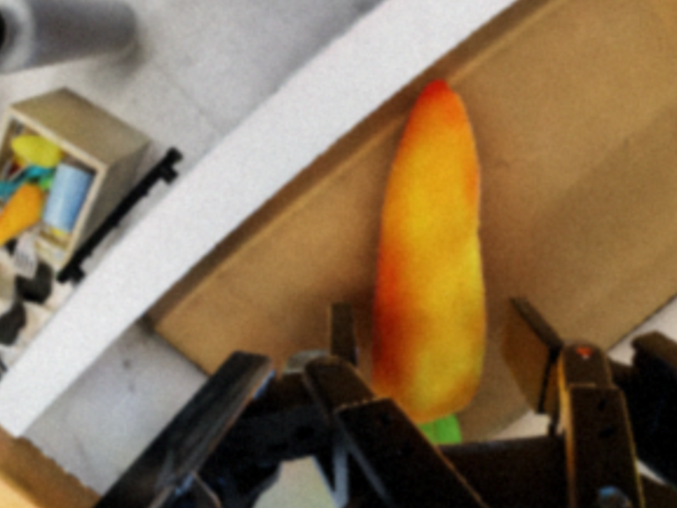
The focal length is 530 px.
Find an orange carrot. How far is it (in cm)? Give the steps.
Position in the image: (411, 357)
Endpoints: (377, 260), (482, 263)
Span in pixels = √((482 - 377)² + (263 - 260)²) = 105 px
True span ≈ 3.1 cm
Depth = focal length × true span / span in pixels = 530 × 3.1 / 105 = 15.6 cm
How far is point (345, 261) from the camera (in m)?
0.173
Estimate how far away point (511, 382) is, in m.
0.203
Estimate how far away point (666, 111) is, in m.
0.153
